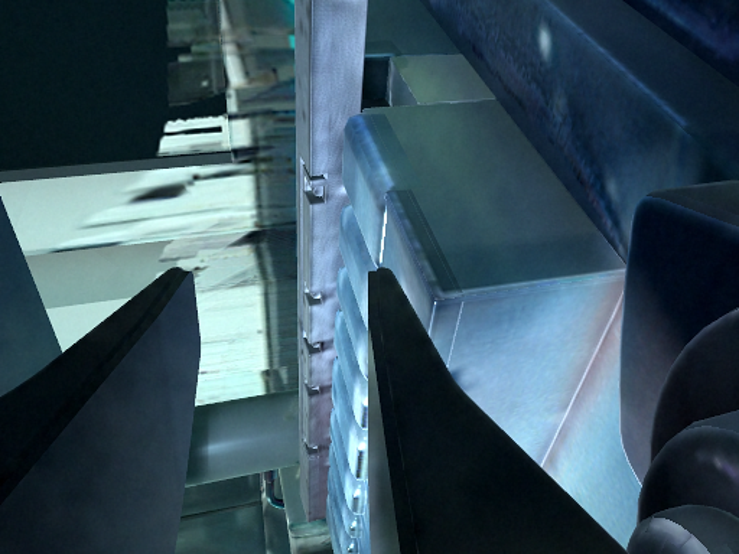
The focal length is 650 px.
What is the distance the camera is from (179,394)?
0.075 m

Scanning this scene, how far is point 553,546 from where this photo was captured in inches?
1.49

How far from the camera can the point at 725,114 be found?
91 millimetres

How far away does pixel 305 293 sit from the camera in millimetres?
181

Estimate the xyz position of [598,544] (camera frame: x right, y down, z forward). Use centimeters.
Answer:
(1.3, 1.6, 3.8)

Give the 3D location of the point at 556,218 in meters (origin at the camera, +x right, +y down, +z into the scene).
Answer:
(0.032, -0.010, 0.109)

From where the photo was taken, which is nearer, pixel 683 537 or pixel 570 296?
pixel 683 537

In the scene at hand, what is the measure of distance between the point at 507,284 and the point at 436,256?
0.038 feet

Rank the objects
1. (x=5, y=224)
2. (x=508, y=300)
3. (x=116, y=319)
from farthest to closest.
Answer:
1. (x=5, y=224)
2. (x=508, y=300)
3. (x=116, y=319)

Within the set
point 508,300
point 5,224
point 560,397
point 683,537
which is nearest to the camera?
point 683,537

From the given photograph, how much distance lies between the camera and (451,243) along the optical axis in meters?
0.103

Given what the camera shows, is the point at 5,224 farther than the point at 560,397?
Yes

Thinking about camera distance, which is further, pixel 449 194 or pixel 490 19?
pixel 490 19

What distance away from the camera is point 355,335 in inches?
5.72

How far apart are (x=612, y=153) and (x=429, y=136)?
36 mm

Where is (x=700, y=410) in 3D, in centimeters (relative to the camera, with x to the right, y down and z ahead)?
(3.1, 1.2, 6.0)

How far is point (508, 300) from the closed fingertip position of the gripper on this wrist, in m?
0.035

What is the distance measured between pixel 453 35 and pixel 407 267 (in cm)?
7.9

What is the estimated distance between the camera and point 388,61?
150 mm

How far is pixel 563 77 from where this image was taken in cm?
11.3

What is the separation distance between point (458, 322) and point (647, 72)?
0.048 m

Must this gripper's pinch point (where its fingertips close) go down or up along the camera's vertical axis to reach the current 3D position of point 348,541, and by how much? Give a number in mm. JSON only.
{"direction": "down", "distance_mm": 79}

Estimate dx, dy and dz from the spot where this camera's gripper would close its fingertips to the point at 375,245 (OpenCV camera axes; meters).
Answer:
(0.012, -0.010, 0.035)

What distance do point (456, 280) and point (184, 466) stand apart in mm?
46

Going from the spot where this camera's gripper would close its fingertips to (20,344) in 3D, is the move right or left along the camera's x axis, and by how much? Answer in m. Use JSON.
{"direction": "left", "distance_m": 0.095}

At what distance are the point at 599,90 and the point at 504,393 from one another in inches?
2.11

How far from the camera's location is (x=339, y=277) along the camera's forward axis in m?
0.157
